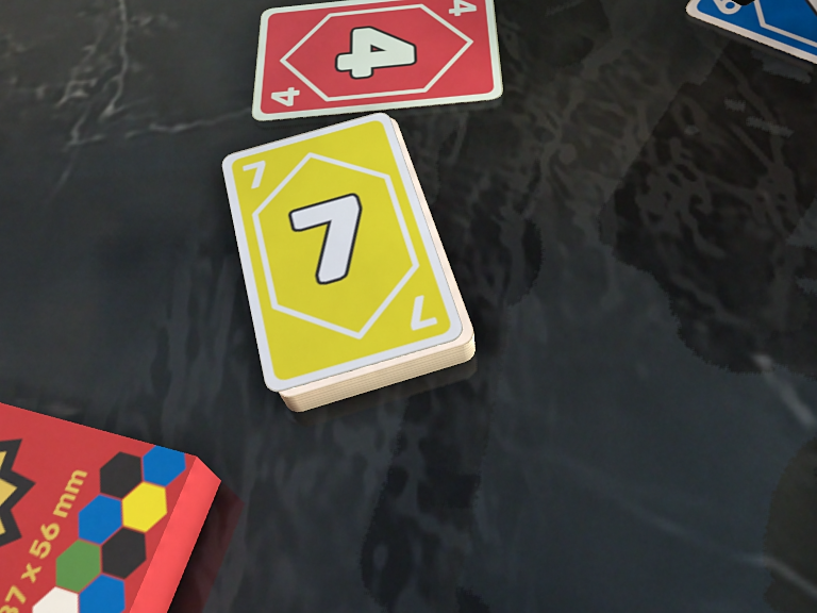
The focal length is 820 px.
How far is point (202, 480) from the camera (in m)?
0.21
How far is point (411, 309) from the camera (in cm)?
22.9
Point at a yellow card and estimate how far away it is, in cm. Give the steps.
Position in the image: (367, 234)
Edges: (243, 276), (426, 222)
Apparent size = √((426 − 243)² + (276 − 222)²) = 191 px
True size ≈ 5.6 cm
Depth = focal length × true size ÷ apparent size = 820 × 5.6 ÷ 191 = 24.0 cm
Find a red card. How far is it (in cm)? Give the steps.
Position in the image: (342, 68)
Edges: (256, 65), (497, 42)
Apparent size = √((497 − 256)² + (65 − 42)²) = 242 px
True size ≈ 8.7 cm
Depth = focal length × true size ÷ apparent size = 820 × 8.7 ÷ 242 = 29.5 cm
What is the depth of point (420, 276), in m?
0.23
